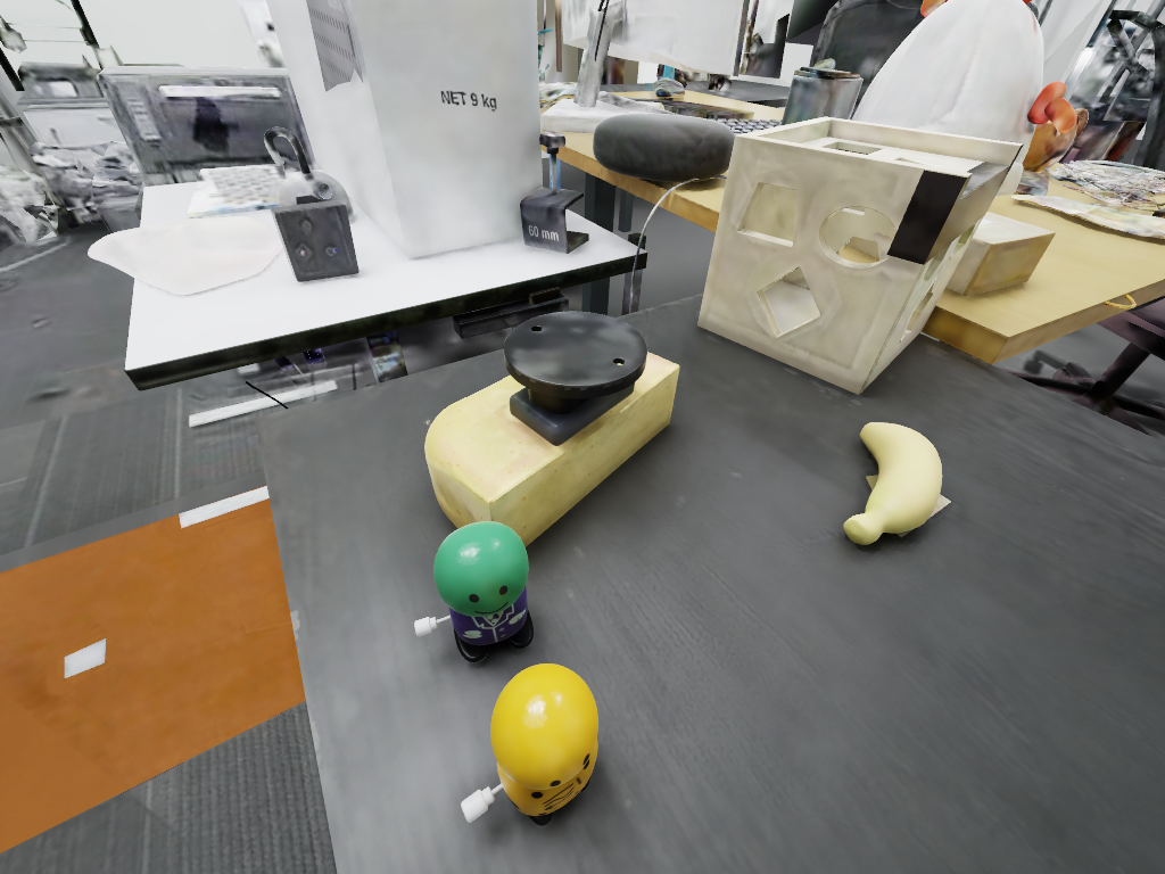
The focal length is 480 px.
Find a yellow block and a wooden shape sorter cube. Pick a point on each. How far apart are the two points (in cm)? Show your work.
Yellow block: pixel (518, 448), depth ≈ 22.4 cm
Wooden shape sorter cube: pixel (817, 303), depth ≈ 33.4 cm
Offset across the image ≈ 21.6 cm
Depth offset = 33.4 − 22.4 = 11.0 cm
Distance = √(offset across the image² + depth offset²) = √(21.6² + 11.0²) = 24.2 cm
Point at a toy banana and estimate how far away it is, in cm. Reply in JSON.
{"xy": [922, 483], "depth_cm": 24.4}
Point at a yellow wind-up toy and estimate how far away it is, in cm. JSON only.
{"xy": [526, 743], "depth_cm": 12.5}
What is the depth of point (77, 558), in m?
1.083
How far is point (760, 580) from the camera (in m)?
0.228
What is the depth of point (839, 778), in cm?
16.9
